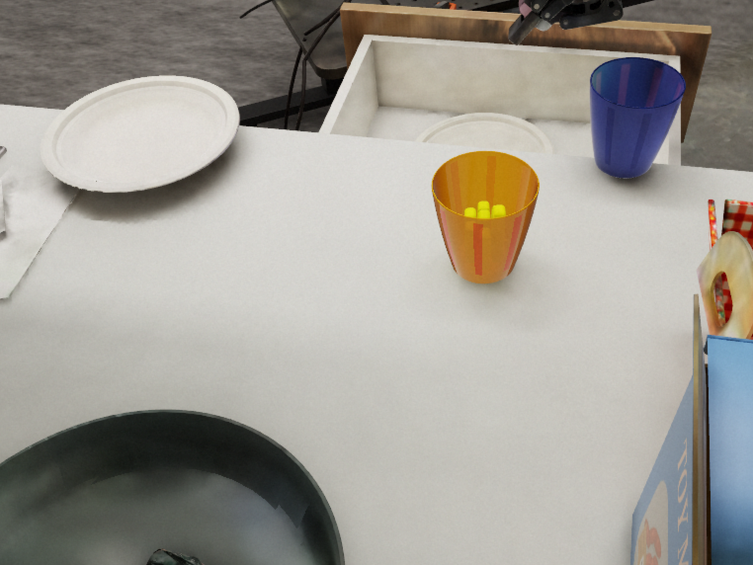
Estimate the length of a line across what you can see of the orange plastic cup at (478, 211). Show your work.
Actual size ≈ 9.9 cm
Opposite edges: (462, 277), (494, 151)
Size in the image = √((494 − 462)² + (277 − 151)²) = 130 px
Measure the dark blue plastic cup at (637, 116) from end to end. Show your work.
Actual size ≈ 10.0 cm
Opposite edges: (637, 57), (637, 176)
Size in the image = 176 − 57 = 119 px
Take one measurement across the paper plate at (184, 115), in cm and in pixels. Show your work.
Actual size ≈ 17.9 cm
Opposite edges: (41, 159), (238, 109)
Size in the image = √((238 − 41)² + (159 − 109)²) = 203 px
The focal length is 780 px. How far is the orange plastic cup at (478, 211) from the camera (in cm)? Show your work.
Distance = focal length × actual size ÷ size in the image = 780 × 9.9 ÷ 130 = 59.4 cm
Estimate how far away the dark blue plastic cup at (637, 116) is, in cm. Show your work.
Distance = focal length × actual size ÷ size in the image = 780 × 10.0 ÷ 119 = 65.5 cm
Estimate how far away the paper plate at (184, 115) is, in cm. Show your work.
Distance = focal length × actual size ÷ size in the image = 780 × 17.9 ÷ 203 = 68.8 cm
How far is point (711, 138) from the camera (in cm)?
215.2
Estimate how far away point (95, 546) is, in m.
0.479
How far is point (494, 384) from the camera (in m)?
0.554
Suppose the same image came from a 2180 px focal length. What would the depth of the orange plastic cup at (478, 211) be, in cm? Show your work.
Distance = focal length × actual size ÷ size in the image = 2180 × 9.9 ÷ 130 = 166.0 cm
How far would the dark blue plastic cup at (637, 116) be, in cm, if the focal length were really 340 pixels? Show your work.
Distance = focal length × actual size ÷ size in the image = 340 × 10.0 ÷ 119 = 28.6 cm
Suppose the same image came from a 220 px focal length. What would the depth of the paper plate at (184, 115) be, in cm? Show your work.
Distance = focal length × actual size ÷ size in the image = 220 × 17.9 ÷ 203 = 19.4 cm
